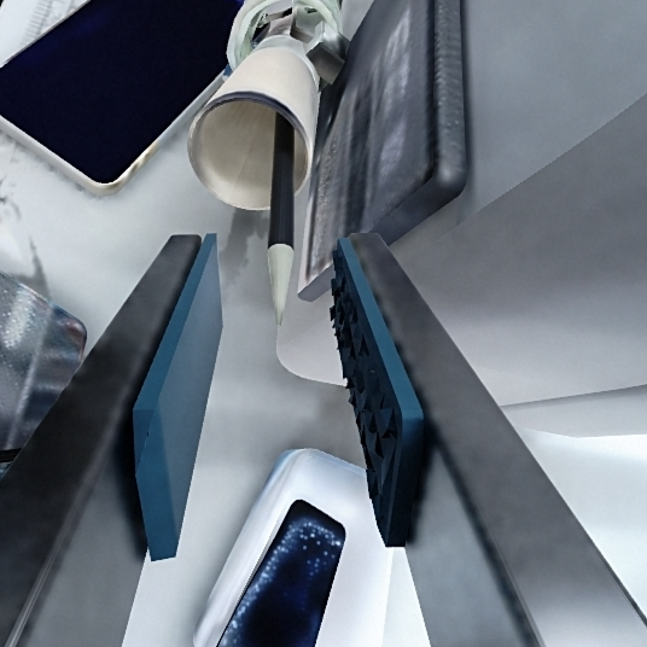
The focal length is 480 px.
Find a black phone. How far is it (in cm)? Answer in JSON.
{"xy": [151, 24], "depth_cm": 25.7}
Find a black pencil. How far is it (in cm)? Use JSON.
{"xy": [283, 213], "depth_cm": 13.3}
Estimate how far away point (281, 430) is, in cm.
22.0
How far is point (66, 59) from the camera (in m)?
0.234
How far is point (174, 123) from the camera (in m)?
0.242
